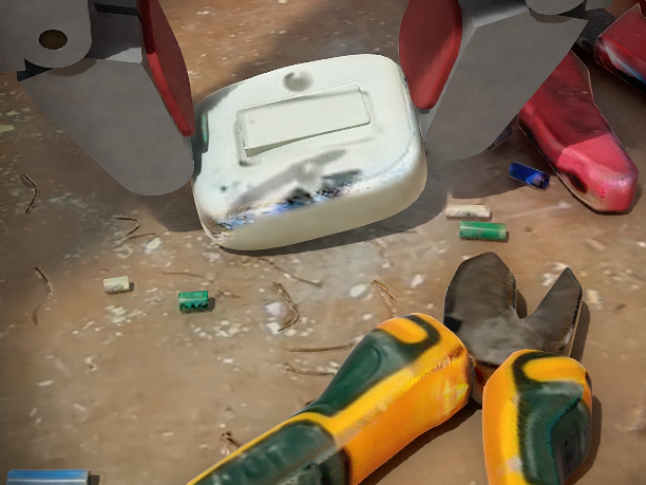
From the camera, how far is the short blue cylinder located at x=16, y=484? 25.2 centimetres
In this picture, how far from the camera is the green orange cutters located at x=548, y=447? 23.5 centimetres
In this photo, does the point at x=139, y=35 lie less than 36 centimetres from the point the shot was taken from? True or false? true
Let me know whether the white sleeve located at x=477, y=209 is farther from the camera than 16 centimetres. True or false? true
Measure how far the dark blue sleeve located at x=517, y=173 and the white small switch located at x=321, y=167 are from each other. 7.1 centimetres
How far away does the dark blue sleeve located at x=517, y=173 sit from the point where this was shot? 33.9 centimetres
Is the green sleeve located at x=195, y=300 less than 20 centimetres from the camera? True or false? false
